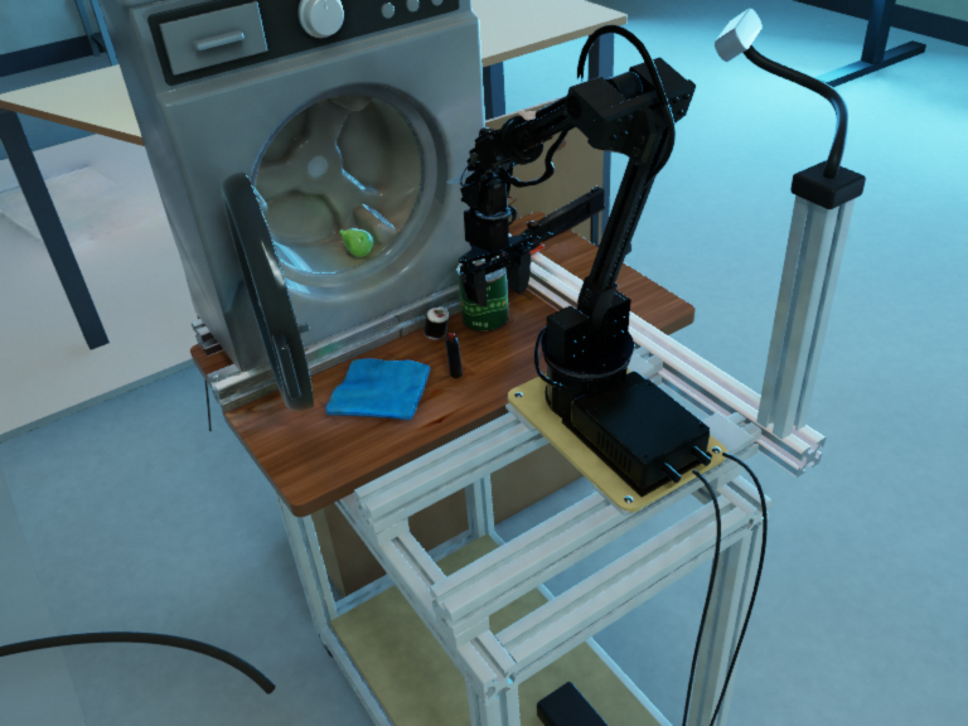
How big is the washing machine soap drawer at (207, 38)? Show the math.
Physical span ≈ 10.0 cm
Endpoints: (166, 49), (262, 25)
Span in the image = √((262 - 166)² + (49 - 25)²) = 99 px
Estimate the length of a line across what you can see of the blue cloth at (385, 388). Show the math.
Physical span ≈ 11.0 cm
Endpoints: (337, 386), (423, 391)
Span in the image = √((423 - 337)² + (391 - 386)²) = 86 px
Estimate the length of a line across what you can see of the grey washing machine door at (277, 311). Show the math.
Physical span ≈ 23.4 cm
Endpoints: (232, 174), (310, 408)
Span in the image = √((310 - 232)² + (408 - 174)²) = 247 px
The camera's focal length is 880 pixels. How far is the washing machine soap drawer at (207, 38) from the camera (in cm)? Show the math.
Distance from the camera = focal length · physical span / span in the image = 880 · 10.0 / 99 = 88.9 cm
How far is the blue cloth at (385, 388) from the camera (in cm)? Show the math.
Distance from the camera = focal length · physical span / span in the image = 880 · 11.0 / 86 = 112.6 cm
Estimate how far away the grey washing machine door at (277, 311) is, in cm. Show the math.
Distance from the camera = focal length · physical span / span in the image = 880 · 23.4 / 247 = 83.4 cm
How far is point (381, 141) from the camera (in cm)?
119.0
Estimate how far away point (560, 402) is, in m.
0.969
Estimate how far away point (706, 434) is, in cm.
89.5
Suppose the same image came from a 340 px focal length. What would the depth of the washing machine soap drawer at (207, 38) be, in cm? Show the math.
Distance from the camera = focal length · physical span / span in the image = 340 · 10.0 / 99 = 34.3 cm
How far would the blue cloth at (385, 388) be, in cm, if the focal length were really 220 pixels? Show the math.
Distance from the camera = focal length · physical span / span in the image = 220 · 11.0 / 86 = 28.1 cm
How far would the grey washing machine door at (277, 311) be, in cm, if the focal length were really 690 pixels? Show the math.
Distance from the camera = focal length · physical span / span in the image = 690 · 23.4 / 247 = 65.4 cm
